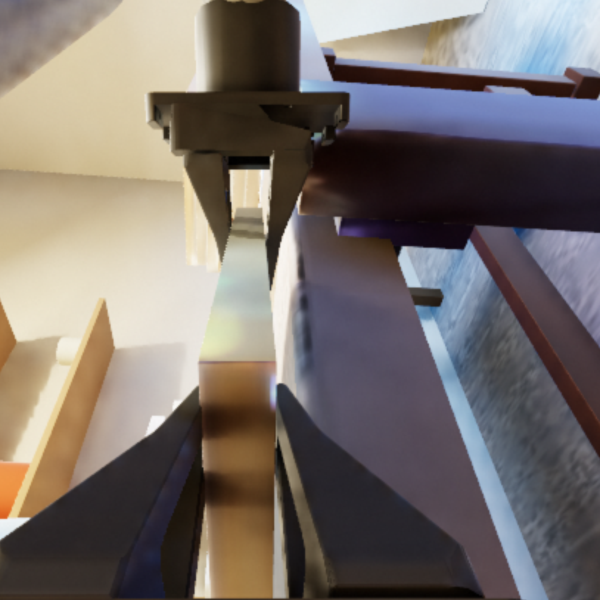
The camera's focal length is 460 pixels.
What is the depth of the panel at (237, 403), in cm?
11.5
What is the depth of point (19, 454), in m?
1.46
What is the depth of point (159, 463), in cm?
8.3
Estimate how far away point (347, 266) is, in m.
0.35
